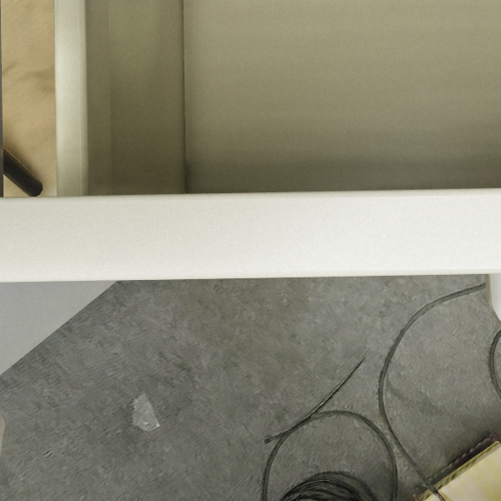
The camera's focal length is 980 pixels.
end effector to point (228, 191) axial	22 cm.
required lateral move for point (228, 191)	Left.
